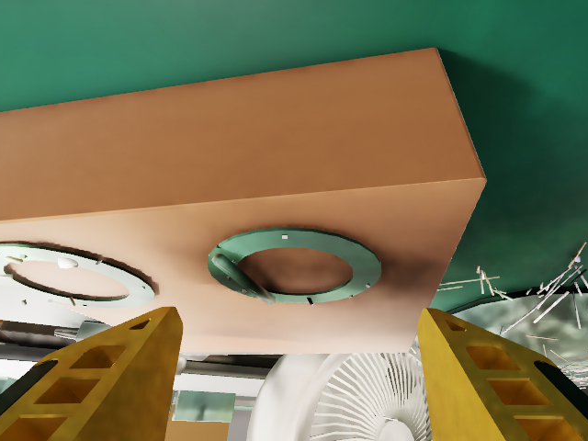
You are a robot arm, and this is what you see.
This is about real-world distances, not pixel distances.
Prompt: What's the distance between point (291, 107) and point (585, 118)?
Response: Straight line: 132 mm.

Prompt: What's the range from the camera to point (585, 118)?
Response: About 132 mm from the camera.

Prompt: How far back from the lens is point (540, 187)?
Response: 171 mm, roughly.

